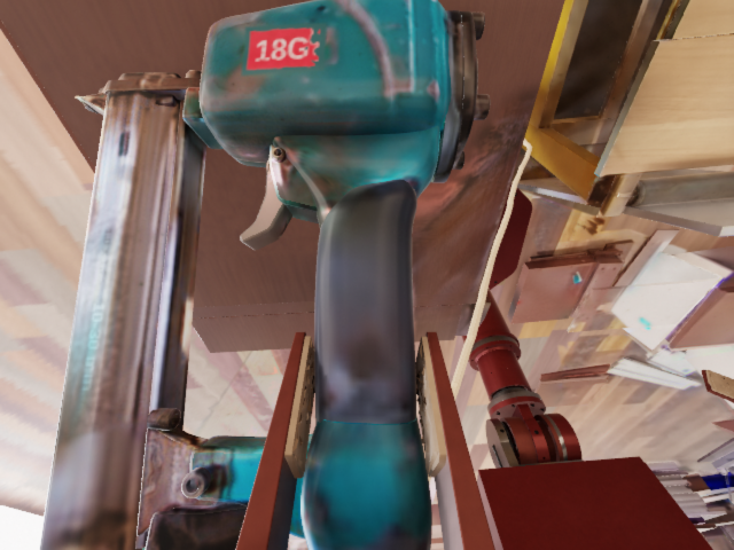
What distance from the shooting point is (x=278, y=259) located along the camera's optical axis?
0.305m

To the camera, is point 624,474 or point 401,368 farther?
point 624,474

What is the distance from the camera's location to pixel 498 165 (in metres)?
0.250

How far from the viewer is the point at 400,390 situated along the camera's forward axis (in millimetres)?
100

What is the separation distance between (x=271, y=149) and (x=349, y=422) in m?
0.108

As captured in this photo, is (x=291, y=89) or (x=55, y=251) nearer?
(x=291, y=89)

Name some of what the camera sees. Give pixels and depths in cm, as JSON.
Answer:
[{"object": "teal pneumatic nail gun", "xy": [334, 71], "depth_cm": 10.9}, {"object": "cream air hose", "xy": [501, 229], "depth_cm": 39.6}]

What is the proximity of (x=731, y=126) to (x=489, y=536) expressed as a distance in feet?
2.750

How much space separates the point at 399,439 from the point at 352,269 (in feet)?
0.184

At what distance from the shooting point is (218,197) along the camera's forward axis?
0.259 metres

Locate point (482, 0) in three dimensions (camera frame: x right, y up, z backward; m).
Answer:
(0.068, 0.163, -0.182)

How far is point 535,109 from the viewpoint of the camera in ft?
3.112

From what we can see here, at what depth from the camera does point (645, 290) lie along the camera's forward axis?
1370 millimetres

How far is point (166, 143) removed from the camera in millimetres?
130

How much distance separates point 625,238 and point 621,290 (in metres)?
0.295

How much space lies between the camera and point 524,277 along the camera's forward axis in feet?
5.044

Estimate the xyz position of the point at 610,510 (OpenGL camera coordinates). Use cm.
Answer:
(38.4, -37.1, -48.3)
